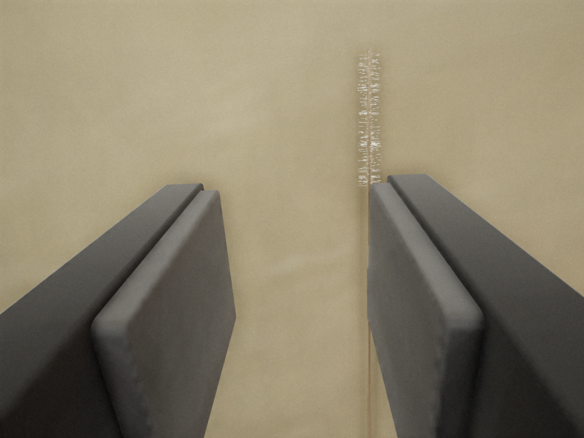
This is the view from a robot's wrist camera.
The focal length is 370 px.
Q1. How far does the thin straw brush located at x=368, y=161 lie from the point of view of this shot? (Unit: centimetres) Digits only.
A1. 9.1

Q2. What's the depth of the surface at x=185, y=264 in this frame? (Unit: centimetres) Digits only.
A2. 4.5

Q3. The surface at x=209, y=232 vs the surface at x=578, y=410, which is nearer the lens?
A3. surface at x=578, y=410

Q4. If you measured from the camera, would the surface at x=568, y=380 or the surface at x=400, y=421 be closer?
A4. surface at x=568, y=380

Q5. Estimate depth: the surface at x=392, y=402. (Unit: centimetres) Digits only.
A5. 5.0

